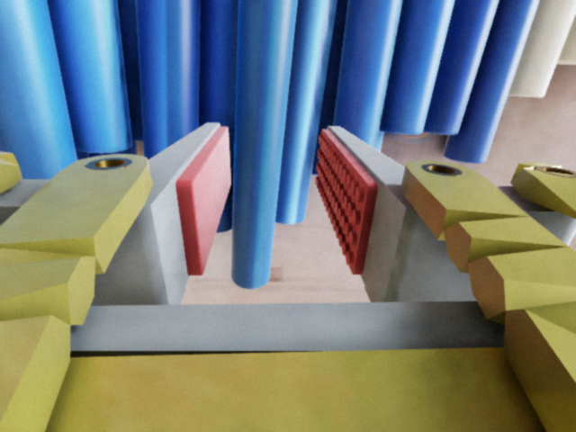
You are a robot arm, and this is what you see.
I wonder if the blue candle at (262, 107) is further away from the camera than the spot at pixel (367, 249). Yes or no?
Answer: yes
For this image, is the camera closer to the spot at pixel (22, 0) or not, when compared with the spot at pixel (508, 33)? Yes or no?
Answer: yes
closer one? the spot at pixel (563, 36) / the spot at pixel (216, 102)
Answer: the spot at pixel (216, 102)
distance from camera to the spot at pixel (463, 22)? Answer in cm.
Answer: 15 cm
